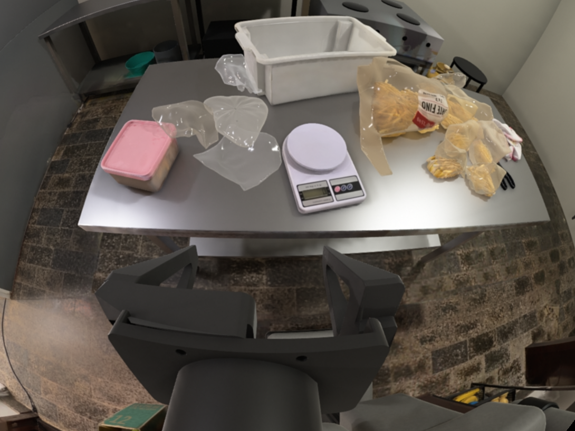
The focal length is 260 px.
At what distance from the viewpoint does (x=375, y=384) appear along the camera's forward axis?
1.105 metres

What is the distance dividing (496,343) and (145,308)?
2.057 metres

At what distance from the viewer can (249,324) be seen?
0.274 feet

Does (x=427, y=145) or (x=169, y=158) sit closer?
(x=169, y=158)

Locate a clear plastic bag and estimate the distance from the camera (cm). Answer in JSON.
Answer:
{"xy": [233, 123], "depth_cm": 57.2}

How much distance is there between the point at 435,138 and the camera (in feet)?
2.226

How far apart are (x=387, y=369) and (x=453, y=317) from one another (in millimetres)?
540

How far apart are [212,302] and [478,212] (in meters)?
0.748

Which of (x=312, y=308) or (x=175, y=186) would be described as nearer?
(x=175, y=186)

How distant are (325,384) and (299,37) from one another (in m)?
0.921

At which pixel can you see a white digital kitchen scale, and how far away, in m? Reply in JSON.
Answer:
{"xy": [314, 167], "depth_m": 0.539}

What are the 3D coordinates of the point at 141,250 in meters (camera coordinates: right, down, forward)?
(-0.838, 0.213, 1.300)

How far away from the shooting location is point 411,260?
141.4 centimetres

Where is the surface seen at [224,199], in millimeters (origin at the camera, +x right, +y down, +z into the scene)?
(-134, -33, 533)

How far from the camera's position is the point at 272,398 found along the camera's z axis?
0.063 m

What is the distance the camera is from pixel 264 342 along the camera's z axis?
75 millimetres

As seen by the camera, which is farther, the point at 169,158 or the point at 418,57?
the point at 418,57

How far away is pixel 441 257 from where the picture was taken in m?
1.434

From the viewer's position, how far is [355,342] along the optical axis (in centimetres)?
7.5

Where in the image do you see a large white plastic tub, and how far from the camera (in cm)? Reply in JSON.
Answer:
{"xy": [333, 58], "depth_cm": 57.2}
